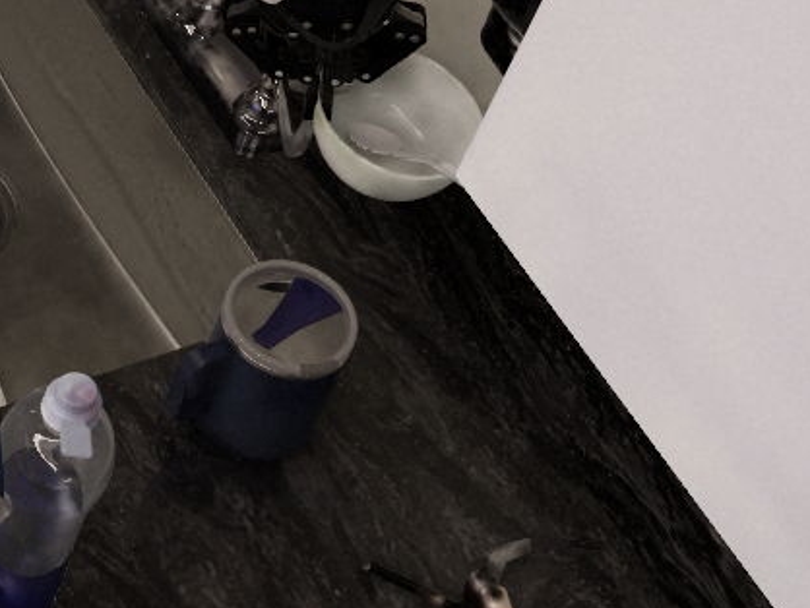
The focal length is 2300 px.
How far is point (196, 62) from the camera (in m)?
1.74
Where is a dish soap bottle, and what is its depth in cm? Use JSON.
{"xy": [31, 510], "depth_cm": 119.0}
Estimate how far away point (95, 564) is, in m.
1.43
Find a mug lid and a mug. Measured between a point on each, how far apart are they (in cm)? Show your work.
Mug lid: at (289, 318), depth: about 147.8 cm
Mug: at (241, 394), depth: about 147.0 cm
Gap in the image plane: about 5.6 cm
Depth gap = 147.8 - 147.0 = 0.8 cm
Distance = sqrt(gap in the image plane^2 + depth gap^2) = sqrt(5.6^2 + 0.8^2) = 5.7 cm
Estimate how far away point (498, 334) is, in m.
1.63
